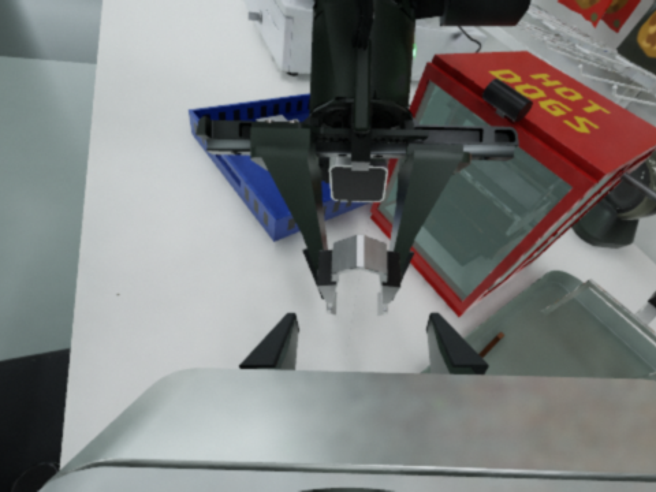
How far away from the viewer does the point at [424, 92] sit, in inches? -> 10.6 in
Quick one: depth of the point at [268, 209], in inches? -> 13.2 in
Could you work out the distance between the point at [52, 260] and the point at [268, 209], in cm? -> 111.7 cm
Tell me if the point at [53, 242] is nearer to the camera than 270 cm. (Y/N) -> Y
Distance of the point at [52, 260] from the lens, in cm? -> 111.6 cm
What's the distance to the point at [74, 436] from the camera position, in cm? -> 22.9 cm
